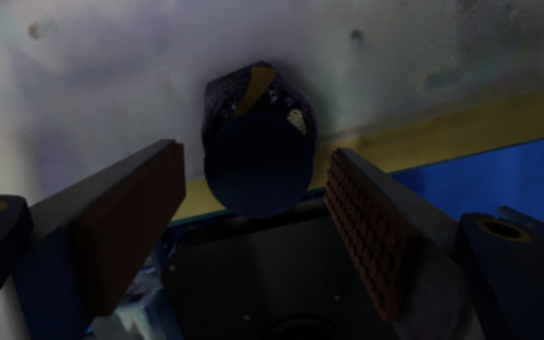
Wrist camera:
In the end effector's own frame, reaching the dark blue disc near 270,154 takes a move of 0.5cm right, 0.4cm up and 0.7cm forward.
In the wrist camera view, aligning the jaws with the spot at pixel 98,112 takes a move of 6.6cm left and 1.9cm up.
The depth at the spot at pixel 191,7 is 10.6cm.
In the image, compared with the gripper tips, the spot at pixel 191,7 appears higher.
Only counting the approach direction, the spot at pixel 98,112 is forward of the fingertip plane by 2.3cm.
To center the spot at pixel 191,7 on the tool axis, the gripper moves 2.4cm left and 5.8cm up.
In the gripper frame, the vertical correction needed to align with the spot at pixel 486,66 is 3.7cm up.
